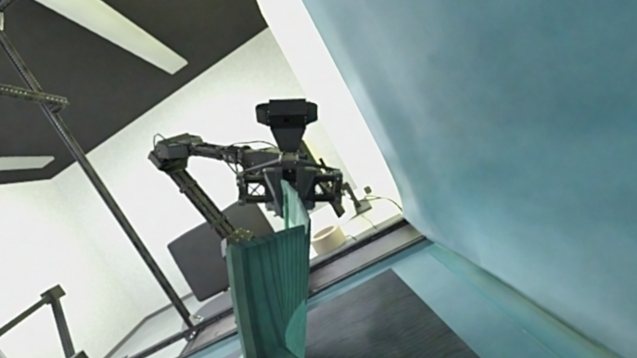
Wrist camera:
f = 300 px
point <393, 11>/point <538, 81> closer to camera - point <538, 81>
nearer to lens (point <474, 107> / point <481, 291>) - point <474, 107>
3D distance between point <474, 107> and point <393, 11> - 15.3 cm
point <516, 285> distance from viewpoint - 40.6 cm
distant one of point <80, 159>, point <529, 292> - point <80, 159>
